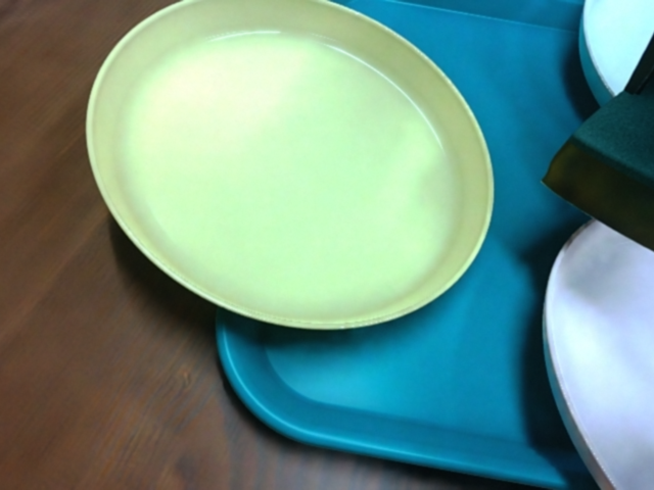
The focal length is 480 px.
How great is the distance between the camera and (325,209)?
8.77 inches

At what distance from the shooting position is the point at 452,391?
200 mm

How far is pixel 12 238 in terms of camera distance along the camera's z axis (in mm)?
223

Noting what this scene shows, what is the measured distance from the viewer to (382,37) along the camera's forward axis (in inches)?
10.42

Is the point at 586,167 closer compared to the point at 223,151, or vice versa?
the point at 586,167

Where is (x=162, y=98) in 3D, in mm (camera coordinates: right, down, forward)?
(-77, -69, 226)

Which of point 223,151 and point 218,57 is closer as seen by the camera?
point 223,151

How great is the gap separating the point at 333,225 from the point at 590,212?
10.7 centimetres

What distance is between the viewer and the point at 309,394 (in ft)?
0.641

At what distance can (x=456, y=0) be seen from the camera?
32.0 centimetres

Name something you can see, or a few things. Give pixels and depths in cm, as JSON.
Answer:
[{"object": "pale yellow plate", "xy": [272, 165], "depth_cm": 22.6}]

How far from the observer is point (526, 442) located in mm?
192

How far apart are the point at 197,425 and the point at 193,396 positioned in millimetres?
11

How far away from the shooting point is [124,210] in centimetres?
18.6

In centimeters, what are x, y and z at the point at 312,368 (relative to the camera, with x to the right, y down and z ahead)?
(-0.6, 5.2, 20.1)

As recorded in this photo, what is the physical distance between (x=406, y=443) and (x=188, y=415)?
0.086m

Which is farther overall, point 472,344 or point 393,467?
point 472,344

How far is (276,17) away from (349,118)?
70 mm
